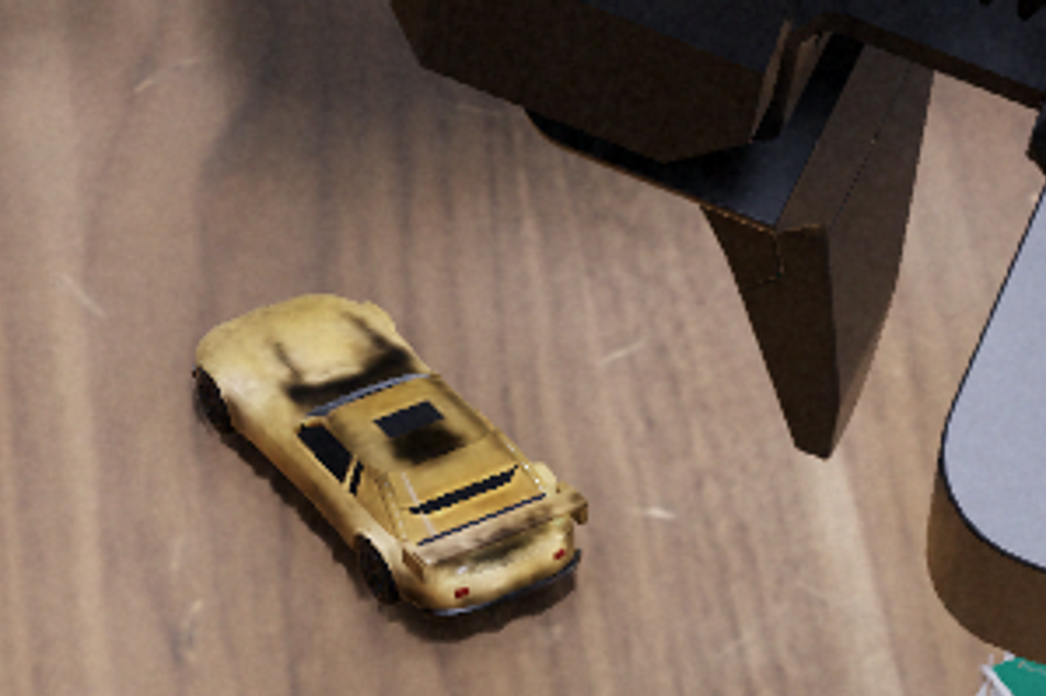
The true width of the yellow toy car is 26 mm.
